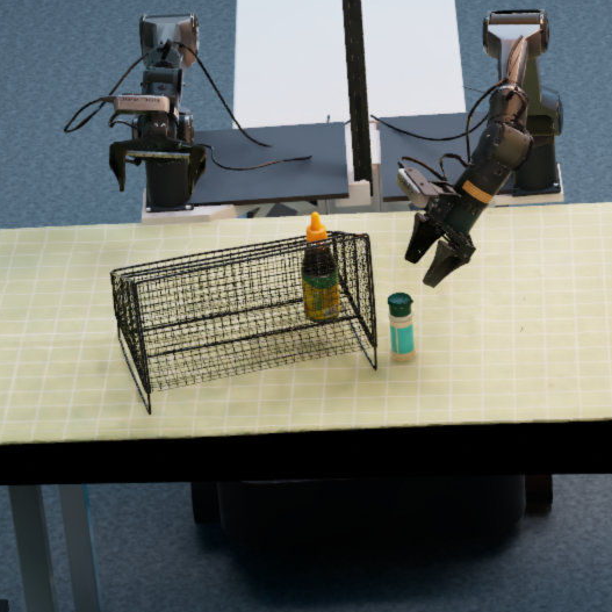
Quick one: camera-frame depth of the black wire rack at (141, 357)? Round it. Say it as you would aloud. Four hundred forty-five centimetres
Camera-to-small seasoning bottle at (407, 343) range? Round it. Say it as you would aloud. Four hundred fifty-three centimetres
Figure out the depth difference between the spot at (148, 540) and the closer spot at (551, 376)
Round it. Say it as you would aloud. Ninety-seven centimetres
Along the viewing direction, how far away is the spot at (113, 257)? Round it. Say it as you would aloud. Four hundred eighty-five centimetres
